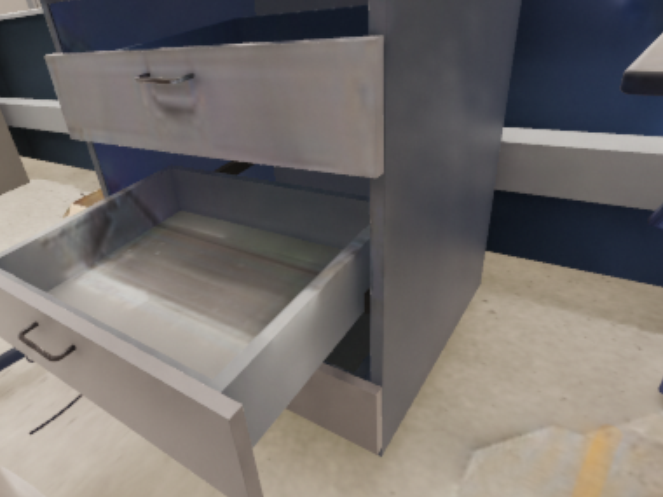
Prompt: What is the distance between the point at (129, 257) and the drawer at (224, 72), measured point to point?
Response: 450 millimeters

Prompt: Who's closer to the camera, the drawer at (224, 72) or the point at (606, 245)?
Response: the drawer at (224, 72)

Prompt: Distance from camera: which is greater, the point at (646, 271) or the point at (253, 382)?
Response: the point at (646, 271)

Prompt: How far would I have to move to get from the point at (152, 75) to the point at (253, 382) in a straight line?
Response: 448 millimeters

